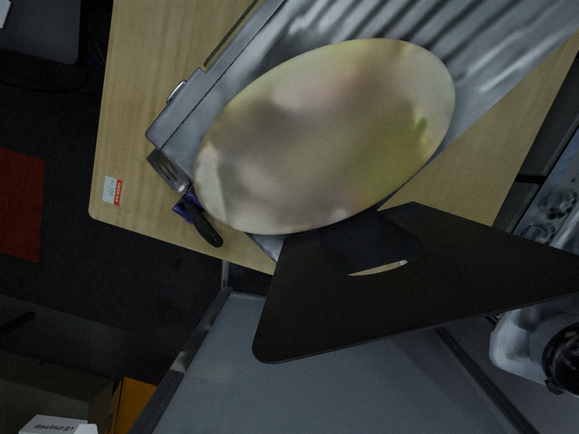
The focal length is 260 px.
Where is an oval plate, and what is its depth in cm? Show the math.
Position in the image: (355, 126)
Edge pixels: (198, 199), (449, 73)
Apparent span = √((449 − 198)² + (199 − 73)²) = 281 px
Physical span ≈ 21.2 cm
Distance from the camera = focal length × physical span ÷ apparent span = 260 × 21.2 ÷ 281 = 19.6 cm
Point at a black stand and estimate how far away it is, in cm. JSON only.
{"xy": [319, 323], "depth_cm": 9.5}
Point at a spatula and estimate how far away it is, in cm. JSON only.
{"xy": [193, 212], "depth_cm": 44.9}
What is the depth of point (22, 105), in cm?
131.7
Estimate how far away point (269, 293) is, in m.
0.134
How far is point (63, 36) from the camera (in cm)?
54.4
